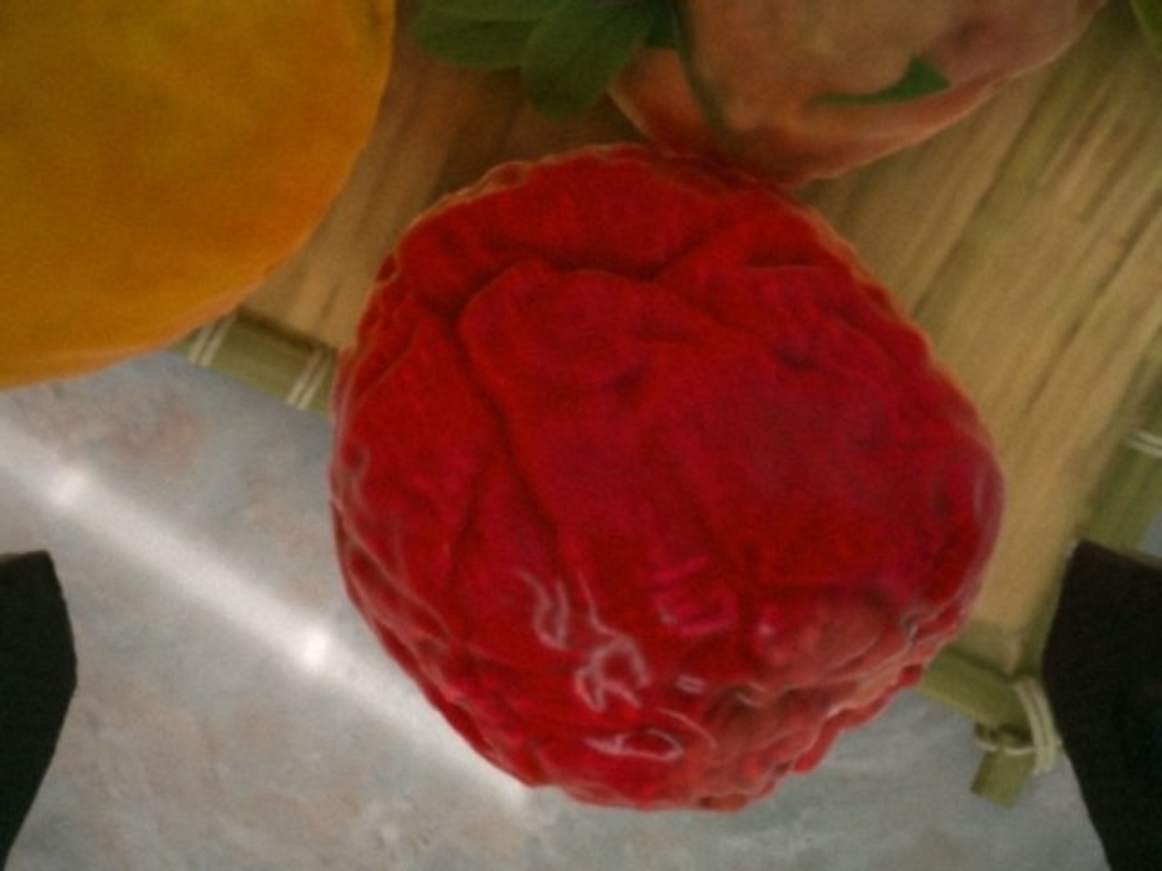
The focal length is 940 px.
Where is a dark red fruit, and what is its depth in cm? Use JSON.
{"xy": [565, 441], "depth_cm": 7.5}
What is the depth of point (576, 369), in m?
0.077
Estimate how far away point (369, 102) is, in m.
0.080
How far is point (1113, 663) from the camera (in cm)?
7.6
